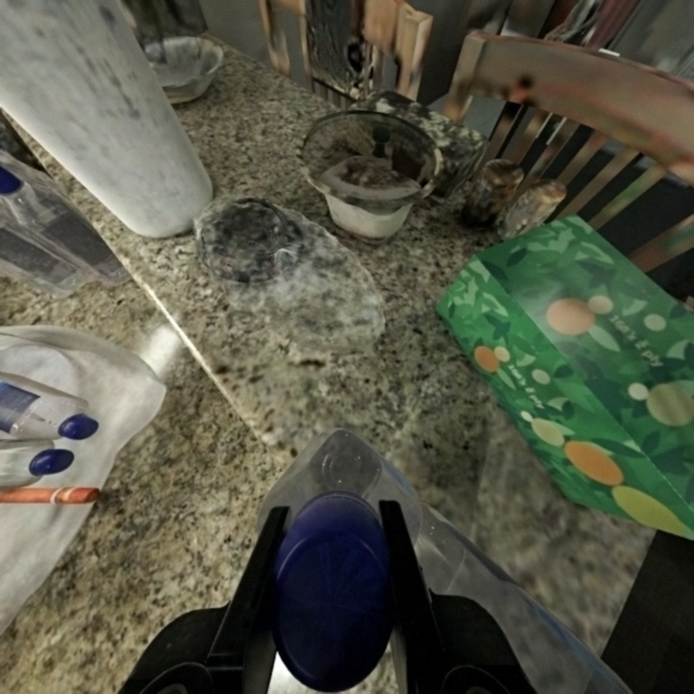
est. distance the wooden chair at 510,68 to the bottle at 23,409: 87 cm
distance from camera to the green box at 549,296: 18 cm
true distance the green box at 549,296 to point 500,74: 46 cm
dist point 154,323 to point 575,623: 64 cm
range to the bottle at 23,409: 29 cm
sensor-to-wooden chair at 510,68 distance: 36 cm
